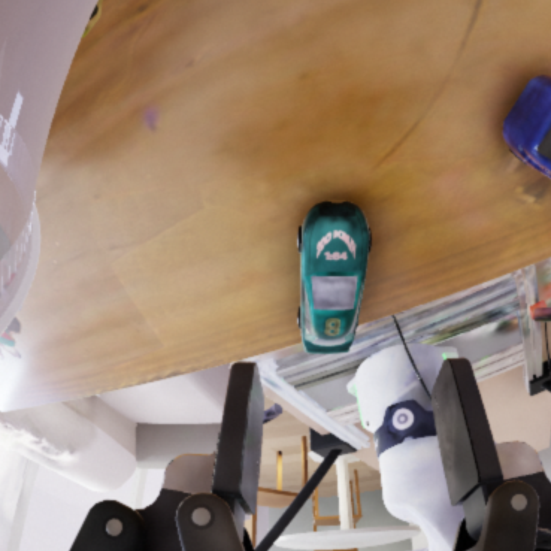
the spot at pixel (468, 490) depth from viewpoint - 0.068 m
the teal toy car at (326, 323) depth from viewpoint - 0.133 m
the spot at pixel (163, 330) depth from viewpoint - 0.177 m
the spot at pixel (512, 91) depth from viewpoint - 0.090 m
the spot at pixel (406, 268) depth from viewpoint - 0.142 m
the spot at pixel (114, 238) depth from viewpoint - 0.140 m
